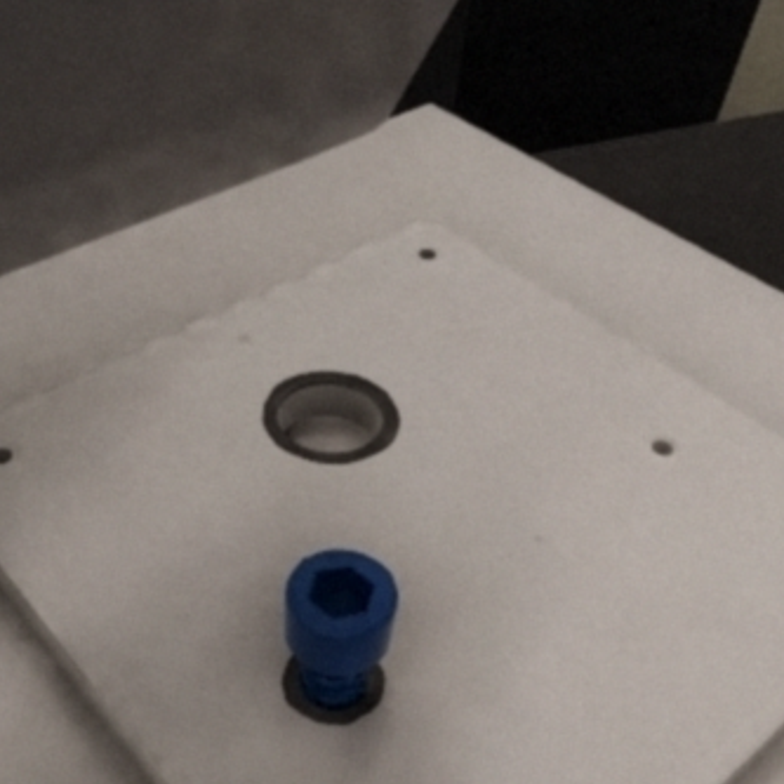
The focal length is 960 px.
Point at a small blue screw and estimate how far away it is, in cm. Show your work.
Position in the image: (335, 643)
Edge pixels: (285, 629), (393, 629)
Size in pixels = 393 - 285 = 108 px
True size ≈ 1.2 cm
Depth = focal length · true size / size in pixels = 960 · 1.2 / 108 = 10.7 cm
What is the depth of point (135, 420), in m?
0.152
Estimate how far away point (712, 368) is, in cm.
17.9
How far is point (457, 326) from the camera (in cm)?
17.1
